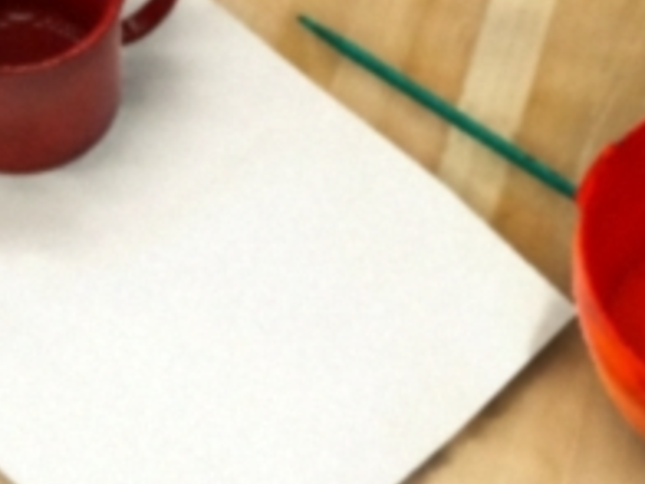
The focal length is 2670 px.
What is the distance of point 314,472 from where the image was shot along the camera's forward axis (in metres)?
0.987

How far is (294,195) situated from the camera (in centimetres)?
105.0

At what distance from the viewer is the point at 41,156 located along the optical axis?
3.400ft

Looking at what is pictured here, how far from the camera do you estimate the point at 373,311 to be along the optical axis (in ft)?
3.363

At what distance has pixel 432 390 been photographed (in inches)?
39.67

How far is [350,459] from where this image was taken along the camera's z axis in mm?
990

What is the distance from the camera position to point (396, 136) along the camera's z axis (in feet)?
3.512

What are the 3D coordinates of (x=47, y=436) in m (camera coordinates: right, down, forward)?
(-0.102, 0.072, 0.987)

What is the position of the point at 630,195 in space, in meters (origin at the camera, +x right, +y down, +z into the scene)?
(0.116, -0.017, 1.013)

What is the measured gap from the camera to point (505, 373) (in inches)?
39.71
